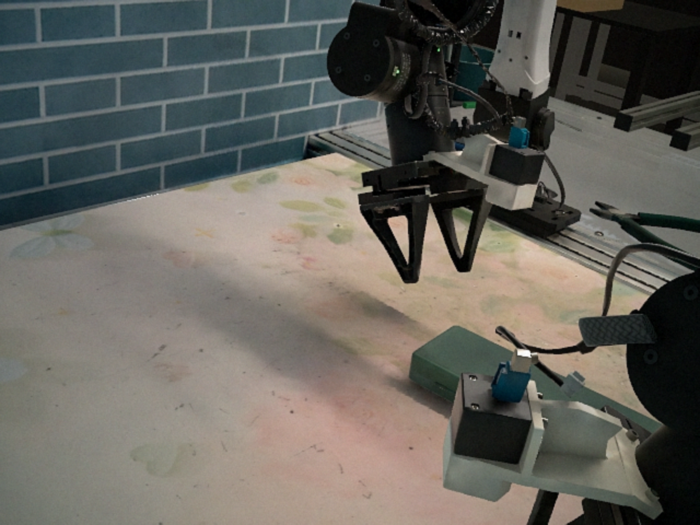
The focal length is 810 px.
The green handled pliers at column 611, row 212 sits 1019 mm from the camera.
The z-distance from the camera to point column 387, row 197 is 678 mm.
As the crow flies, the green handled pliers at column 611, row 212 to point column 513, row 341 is 704 mm.
